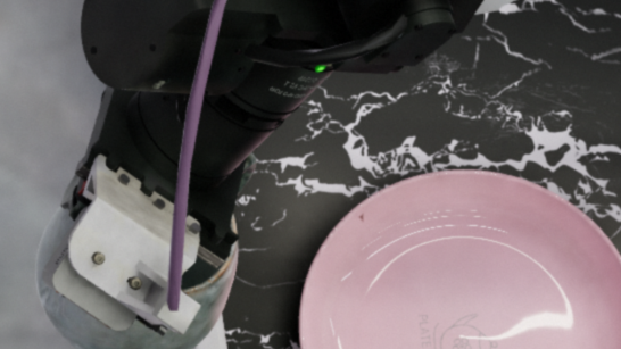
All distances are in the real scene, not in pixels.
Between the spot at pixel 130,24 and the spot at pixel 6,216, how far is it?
0.50 m
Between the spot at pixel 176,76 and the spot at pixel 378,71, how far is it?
0.09 m
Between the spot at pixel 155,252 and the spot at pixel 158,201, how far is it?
0.04 m
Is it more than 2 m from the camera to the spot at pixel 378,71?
no
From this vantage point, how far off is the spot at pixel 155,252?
1.33 m
